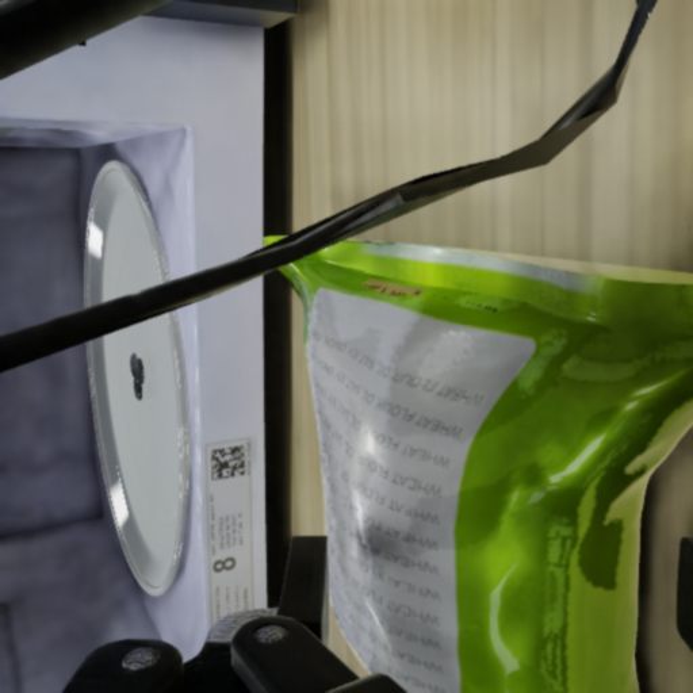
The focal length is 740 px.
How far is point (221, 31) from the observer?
28.9 centimetres

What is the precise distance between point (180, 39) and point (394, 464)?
0.201 m

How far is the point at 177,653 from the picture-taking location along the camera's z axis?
0.346 feet

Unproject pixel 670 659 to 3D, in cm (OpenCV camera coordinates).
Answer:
(7.4, 7.1, 16.8)

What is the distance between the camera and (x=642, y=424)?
0.428 feet

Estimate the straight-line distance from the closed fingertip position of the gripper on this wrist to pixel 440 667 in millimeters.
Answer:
26

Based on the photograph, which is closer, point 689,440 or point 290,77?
point 689,440

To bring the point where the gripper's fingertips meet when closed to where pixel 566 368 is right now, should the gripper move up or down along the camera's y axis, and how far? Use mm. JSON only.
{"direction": "up", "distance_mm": 44}

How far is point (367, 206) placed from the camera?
0.068 metres

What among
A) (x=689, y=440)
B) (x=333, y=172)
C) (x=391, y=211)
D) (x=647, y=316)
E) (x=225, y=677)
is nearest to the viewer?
(x=391, y=211)

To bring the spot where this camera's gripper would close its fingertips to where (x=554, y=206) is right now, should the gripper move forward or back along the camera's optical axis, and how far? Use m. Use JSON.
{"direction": "forward", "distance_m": 0.025}

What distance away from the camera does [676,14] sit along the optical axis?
153 mm

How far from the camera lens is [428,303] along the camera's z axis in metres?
0.185

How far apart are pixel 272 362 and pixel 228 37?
150 mm

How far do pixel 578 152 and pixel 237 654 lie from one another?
13.7 cm

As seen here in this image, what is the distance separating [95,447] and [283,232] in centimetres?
31.8

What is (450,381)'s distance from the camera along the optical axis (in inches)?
6.45

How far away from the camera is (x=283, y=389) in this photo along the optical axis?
358 millimetres

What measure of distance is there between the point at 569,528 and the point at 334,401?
71 mm

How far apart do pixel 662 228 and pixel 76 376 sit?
1.615 ft

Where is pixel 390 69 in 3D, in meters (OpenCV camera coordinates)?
(0.015, -0.093, 0.250)

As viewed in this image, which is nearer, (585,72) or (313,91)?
(585,72)

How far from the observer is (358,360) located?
0.190 meters

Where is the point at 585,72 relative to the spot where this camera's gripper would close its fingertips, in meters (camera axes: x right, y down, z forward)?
(0.024, -0.113, 0.012)

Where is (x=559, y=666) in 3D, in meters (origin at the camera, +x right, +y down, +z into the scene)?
(0.044, 0.066, 0.152)

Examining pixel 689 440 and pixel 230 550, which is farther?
pixel 230 550

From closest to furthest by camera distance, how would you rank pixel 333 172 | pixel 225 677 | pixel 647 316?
pixel 225 677 → pixel 647 316 → pixel 333 172
